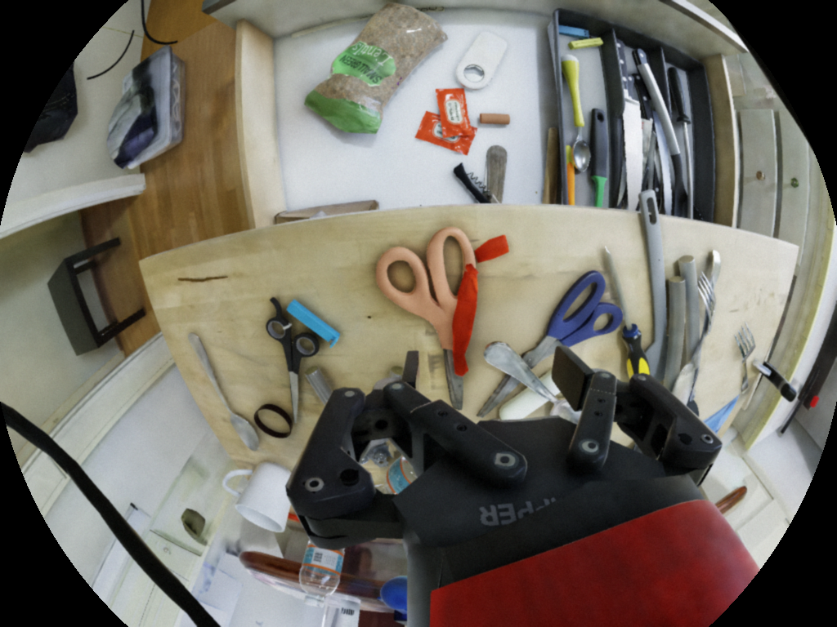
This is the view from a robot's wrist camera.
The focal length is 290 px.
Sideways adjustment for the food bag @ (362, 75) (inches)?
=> left: 4.6 inches
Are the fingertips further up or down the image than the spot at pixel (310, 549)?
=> up
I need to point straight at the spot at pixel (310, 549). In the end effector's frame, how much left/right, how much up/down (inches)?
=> left: 8.1 inches, down: 14.3 inches
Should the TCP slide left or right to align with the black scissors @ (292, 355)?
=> left
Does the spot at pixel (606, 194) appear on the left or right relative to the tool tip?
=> right
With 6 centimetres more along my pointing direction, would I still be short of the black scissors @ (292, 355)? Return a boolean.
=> true
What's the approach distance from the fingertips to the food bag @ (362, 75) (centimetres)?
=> 19.2 centimetres
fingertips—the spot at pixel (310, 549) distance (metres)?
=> 0.421 metres
